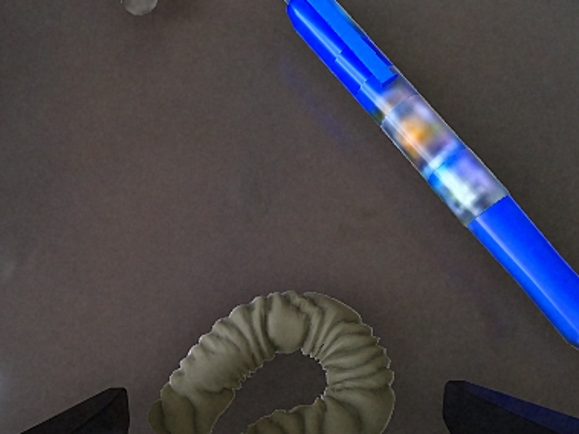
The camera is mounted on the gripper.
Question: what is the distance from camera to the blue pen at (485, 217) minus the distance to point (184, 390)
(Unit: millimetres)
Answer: 29

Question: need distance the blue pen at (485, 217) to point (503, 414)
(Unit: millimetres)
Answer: 56

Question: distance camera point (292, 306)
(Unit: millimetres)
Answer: 109

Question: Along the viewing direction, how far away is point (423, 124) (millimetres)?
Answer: 133

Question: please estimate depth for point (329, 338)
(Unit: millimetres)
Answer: 107

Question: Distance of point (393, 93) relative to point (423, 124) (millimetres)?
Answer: 12

